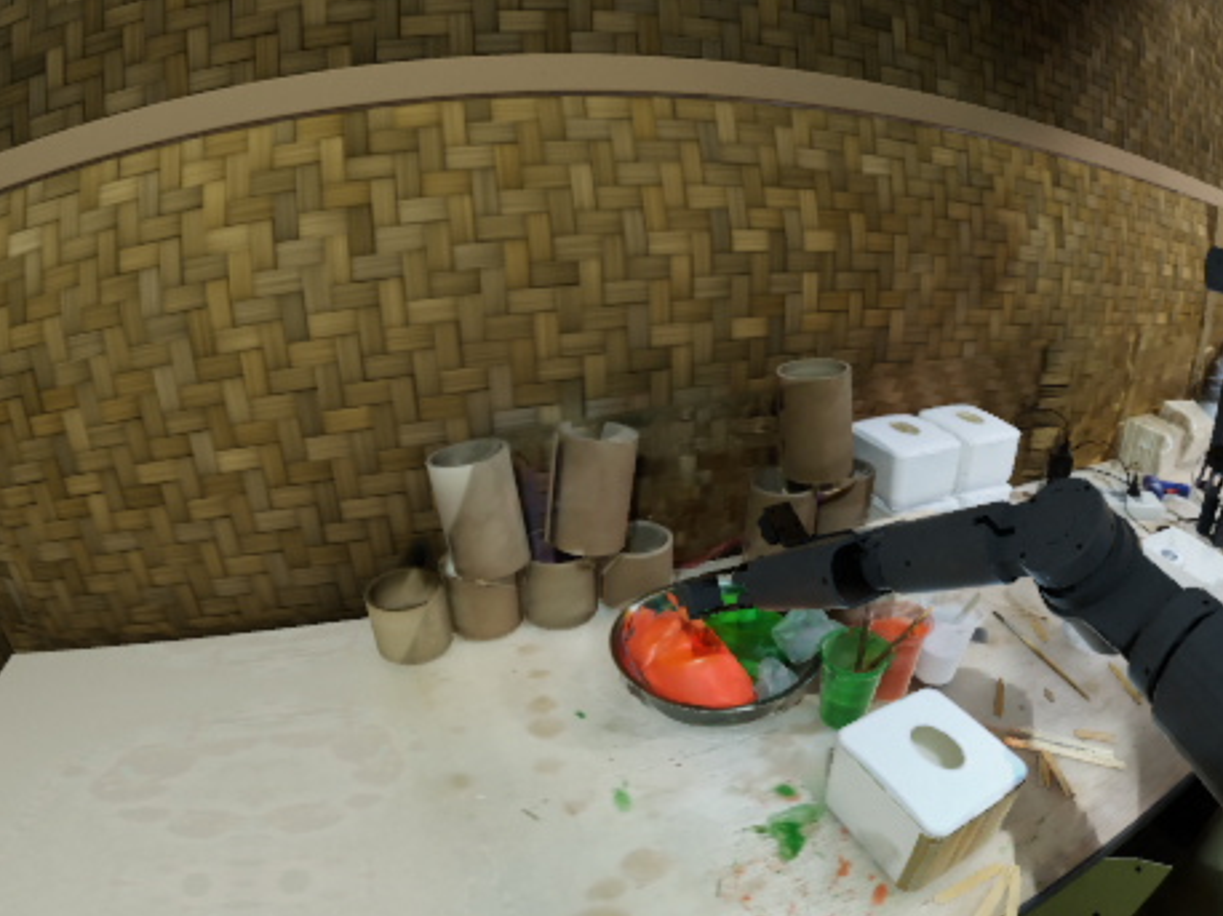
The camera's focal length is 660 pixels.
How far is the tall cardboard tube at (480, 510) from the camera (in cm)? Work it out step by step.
Actual span ≈ 15.7 cm
Edges: (464, 443), (498, 579)
Span in pixels = √((498 − 464)² + (579 − 443)²) = 140 px
Depth = focal length × actual span ÷ span in pixels = 660 × 15.7 ÷ 140 = 74.0 cm
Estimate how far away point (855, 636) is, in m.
0.594
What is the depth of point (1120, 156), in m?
0.851
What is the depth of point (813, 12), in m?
0.688
